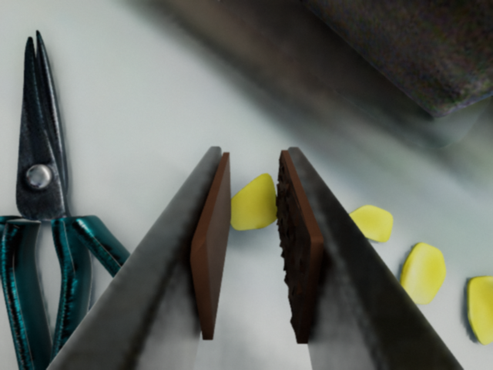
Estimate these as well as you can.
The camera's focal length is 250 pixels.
To line the hand up with the green handled scissors seen at (37, 123), how far left or right, and how far up or down, in centimeters?
Answer: 9.1 left, then 1.5 up
Does the TCP fall short of the green handled scissors seen at (37, 123) after 6 centimeters along its heading? Return a boolean.
Answer: false
